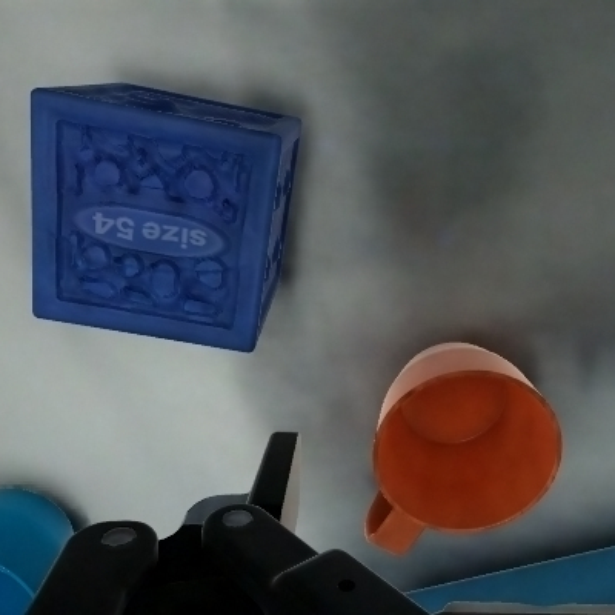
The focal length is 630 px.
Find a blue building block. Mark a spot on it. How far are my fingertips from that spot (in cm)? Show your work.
Where the fingertips would meet: at (461, 448), depth: about 17.0 cm
Blue building block: at (209, 180), depth: about 14.0 cm
Ahead = object depth - fingertip depth = 14.0 - 17.0 = -3.0 cm
Right of the fingertips: about -6.0 cm
Down from the fingertips: about -6.6 cm
Total distance = sqrt(ahead^2 + right^2 + down^2) = sqrt((-3.0)^2 + (-6.0)^2 + (-6.6)^2) = 9.4 cm
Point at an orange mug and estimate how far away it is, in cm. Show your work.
Location: (498, 457)
Opposite edges: (458, 533), (478, 347)
Apparent span = sqrt((478 - 458)^2 + (533 - 347)^2) = 187 px
Actual span: about 5.8 cm
Distance from the camera = focal length * actual span / apparent span = 630 * 5.8 / 187 = 19.5 cm
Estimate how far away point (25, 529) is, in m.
0.21
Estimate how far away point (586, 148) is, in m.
0.19
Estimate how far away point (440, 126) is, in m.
0.19
